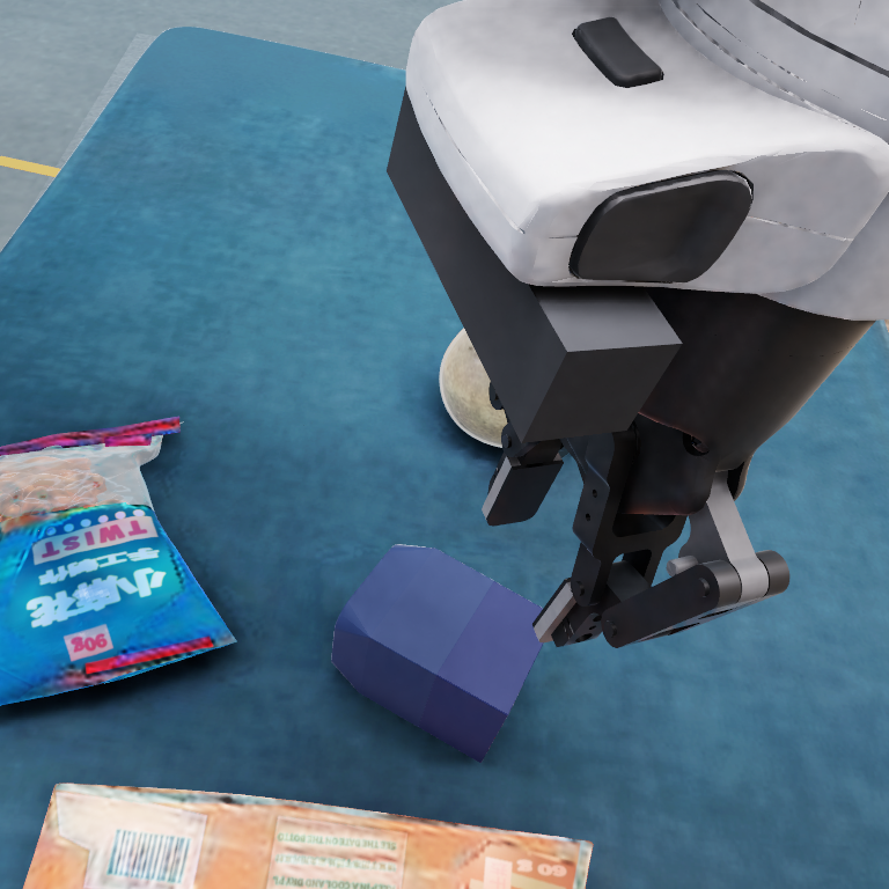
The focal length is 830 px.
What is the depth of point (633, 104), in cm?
14.4
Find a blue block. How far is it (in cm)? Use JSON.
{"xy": [467, 648], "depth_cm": 39.3}
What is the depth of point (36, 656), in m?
0.405
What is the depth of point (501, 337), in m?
0.164
